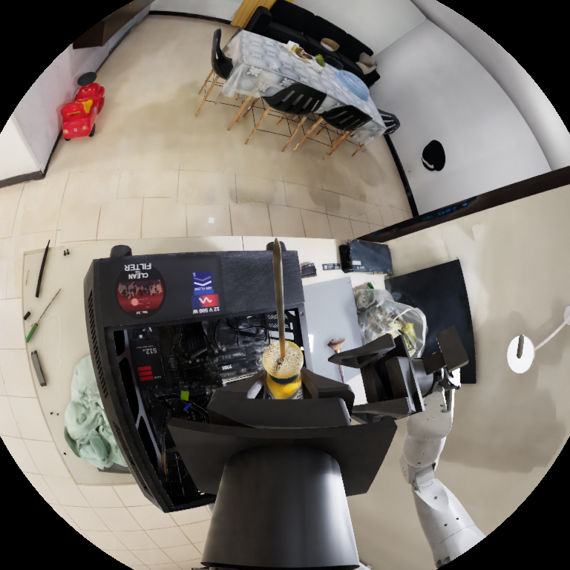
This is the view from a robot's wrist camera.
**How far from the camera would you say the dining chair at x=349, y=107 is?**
The camera is separated from the dining chair at x=349, y=107 by 134.5 cm.

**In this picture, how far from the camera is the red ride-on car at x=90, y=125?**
Seen from the camera, the red ride-on car at x=90, y=125 lies at a depth of 84.4 cm.

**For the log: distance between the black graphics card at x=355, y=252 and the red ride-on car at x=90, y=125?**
The distance separating the black graphics card at x=355, y=252 and the red ride-on car at x=90, y=125 is roughly 194.0 cm.

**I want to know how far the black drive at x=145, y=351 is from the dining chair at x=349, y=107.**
The distance of the black drive at x=145, y=351 from the dining chair at x=349, y=107 is about 201.0 cm.

